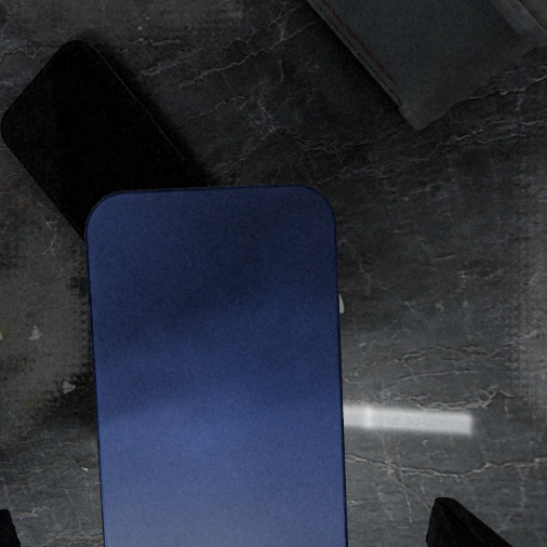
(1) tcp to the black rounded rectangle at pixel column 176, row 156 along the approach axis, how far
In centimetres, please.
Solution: About 15.8 centimetres
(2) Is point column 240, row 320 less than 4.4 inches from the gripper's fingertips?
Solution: Yes
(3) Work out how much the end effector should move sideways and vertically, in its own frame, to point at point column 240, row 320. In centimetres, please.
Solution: Right: 0.7 centimetres and up: 3.5 centimetres
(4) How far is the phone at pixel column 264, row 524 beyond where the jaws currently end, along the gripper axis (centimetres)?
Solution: About 2.1 centimetres
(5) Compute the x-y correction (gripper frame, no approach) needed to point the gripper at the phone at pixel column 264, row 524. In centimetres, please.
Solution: Right: 1.4 centimetres and down: 2.2 centimetres
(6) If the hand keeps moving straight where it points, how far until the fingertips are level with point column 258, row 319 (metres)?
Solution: About 0.039 metres
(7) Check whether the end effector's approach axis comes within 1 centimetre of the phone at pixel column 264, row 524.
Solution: No
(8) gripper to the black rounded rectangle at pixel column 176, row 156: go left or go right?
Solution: Left
